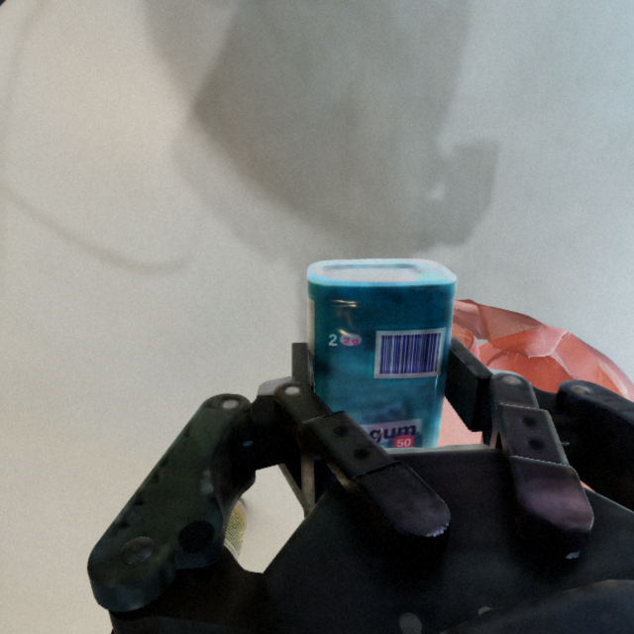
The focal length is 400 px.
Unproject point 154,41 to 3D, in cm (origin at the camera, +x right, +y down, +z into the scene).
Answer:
(-8.1, -13.8, 19.7)

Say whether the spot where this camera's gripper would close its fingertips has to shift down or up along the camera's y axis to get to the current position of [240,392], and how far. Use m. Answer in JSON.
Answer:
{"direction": "down", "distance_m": 0.032}

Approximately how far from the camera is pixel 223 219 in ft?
0.735

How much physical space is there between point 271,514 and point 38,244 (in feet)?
0.770

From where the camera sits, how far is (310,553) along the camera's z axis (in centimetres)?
7.0

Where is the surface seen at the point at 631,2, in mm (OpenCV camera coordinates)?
(153, -153, 192)

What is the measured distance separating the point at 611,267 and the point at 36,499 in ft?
1.354

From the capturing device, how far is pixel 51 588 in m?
0.313

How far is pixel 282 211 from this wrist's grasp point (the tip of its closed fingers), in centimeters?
10.2

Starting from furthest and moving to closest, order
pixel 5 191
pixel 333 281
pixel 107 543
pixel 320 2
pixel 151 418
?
pixel 151 418 → pixel 5 191 → pixel 320 2 → pixel 333 281 → pixel 107 543

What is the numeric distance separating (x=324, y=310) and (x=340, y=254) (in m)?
0.095

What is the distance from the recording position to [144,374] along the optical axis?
0.835 ft

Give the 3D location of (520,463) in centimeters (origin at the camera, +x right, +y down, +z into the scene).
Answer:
(4.1, 3.0, 8.0)

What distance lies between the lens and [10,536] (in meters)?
0.296

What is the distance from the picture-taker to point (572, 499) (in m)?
0.071

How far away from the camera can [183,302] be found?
0.239 meters

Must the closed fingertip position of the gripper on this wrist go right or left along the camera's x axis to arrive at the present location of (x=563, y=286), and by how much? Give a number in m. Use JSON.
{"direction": "right", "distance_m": 0.123}

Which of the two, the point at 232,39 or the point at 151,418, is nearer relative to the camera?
the point at 232,39

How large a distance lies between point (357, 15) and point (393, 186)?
8.3 centimetres

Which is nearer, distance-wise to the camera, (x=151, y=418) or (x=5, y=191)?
(x=5, y=191)

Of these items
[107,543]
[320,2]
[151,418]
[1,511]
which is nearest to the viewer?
[107,543]

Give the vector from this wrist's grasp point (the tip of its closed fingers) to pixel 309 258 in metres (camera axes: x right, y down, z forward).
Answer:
(-0.028, -0.052, 0.059)

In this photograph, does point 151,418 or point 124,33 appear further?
point 151,418

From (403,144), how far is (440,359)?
0.125 m

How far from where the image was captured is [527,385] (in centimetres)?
12.1

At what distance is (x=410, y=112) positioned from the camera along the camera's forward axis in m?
0.207

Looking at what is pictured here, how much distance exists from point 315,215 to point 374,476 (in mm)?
172
